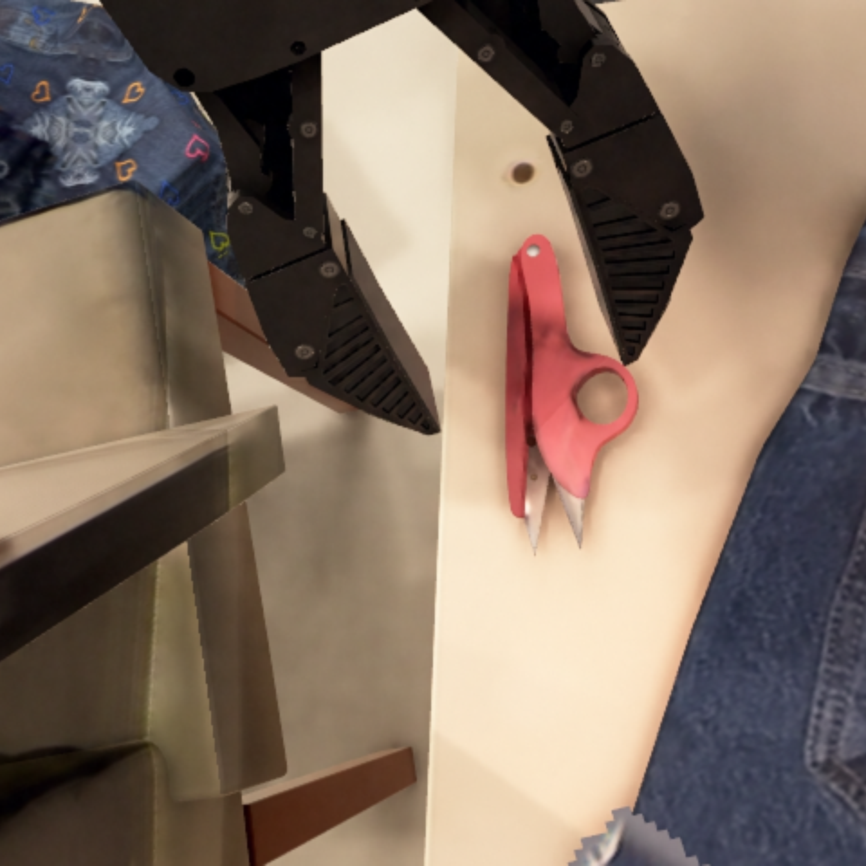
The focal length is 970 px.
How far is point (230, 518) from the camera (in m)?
0.713
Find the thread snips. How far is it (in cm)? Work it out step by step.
Pixel: (549, 406)
Edges: (505, 395), (638, 395)
Span in pixels = 638 - 505 = 133 px
Real span ≈ 4.6 cm
Distance from the camera = focal length * real span / span in pixels = 970 * 4.6 / 133 = 33.5 cm
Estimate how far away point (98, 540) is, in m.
0.414
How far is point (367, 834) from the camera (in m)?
1.086
